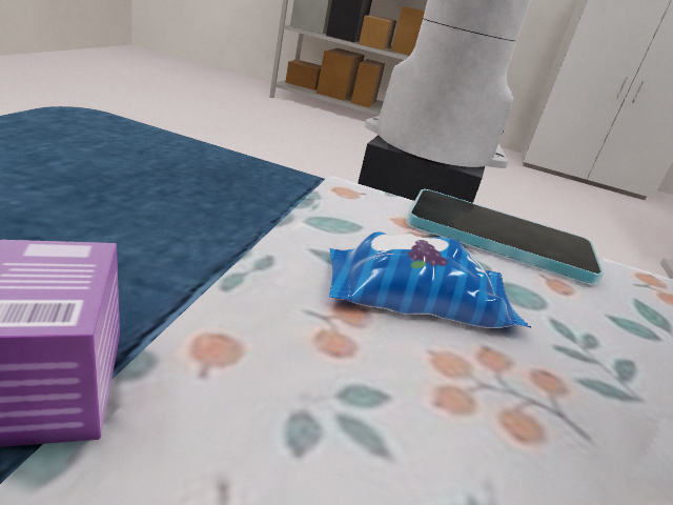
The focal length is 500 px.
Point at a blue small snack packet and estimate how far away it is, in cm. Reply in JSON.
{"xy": [437, 273], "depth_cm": 28.9}
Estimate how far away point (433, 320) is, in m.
0.296
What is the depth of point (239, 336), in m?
0.248
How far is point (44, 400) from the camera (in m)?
0.168
